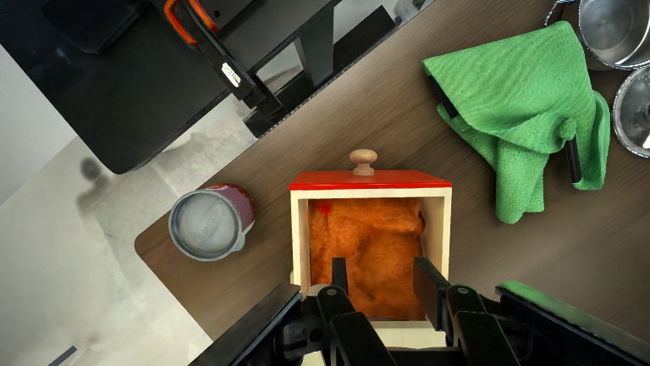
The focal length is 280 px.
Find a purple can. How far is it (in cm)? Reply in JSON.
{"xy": [235, 191], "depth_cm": 27.8}
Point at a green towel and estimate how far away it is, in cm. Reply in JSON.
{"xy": [505, 81], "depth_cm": 23.7}
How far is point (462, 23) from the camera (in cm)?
27.2
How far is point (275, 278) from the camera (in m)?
0.314
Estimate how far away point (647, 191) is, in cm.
29.1
